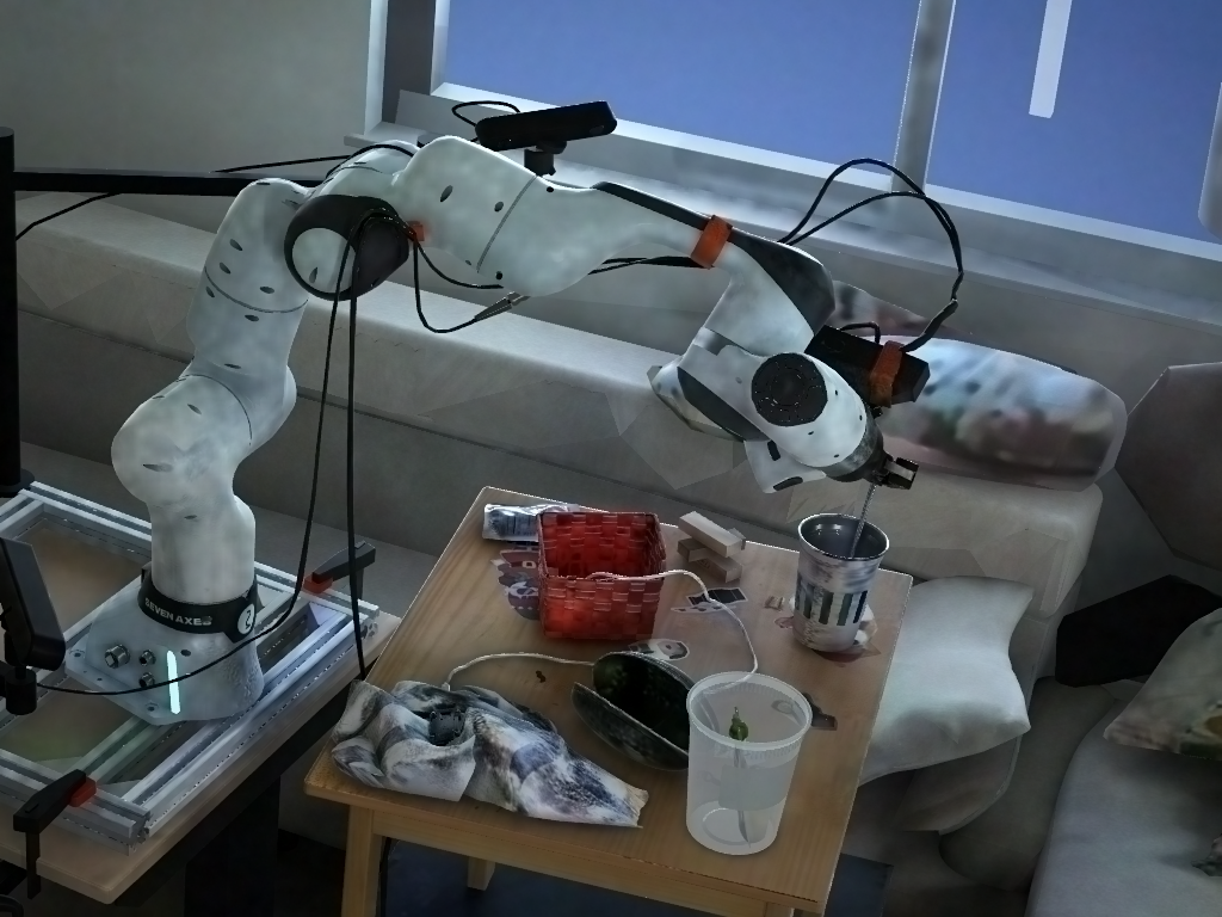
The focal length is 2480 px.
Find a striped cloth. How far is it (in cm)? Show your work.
Pixel: (393, 738)
Edges: (338, 720), (607, 771)
Size in the image = √((607 - 338)² + (771 - 720)²) = 274 px
Real size ≈ 26.3 cm
Depth = focal length × real size / size in the image = 2480 × 26.3 / 274 = 238.0 cm
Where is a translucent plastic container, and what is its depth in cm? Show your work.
Pixel: (736, 798)
Edges: (749, 672), (749, 853)
Size in the image = 853 - 672 = 181 px
Real size ≈ 16.8 cm
Depth = focal length × real size / size in the image = 2480 × 16.8 / 181 = 230.2 cm
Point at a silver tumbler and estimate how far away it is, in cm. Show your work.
Pixel: (826, 546)
Edges: (837, 651), (844, 514)
Size in the image = √((844 - 837)² + (651 - 514)²) = 137 px
Real size ≈ 14.5 cm
Depth = focal length × real size / size in the image = 2480 × 14.5 / 137 = 262.5 cm
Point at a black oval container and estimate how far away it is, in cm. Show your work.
Pixel: (658, 728)
Edges: (621, 753), (653, 657)
Size in the image = √((653 - 621)² + (753 - 657)²) = 101 px
Real size ≈ 10.2 cm
Depth = focal length × real size / size in the image = 2480 × 10.2 / 101 = 250.5 cm
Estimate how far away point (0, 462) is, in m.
3.162
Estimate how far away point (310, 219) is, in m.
2.350
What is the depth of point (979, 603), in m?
3.500
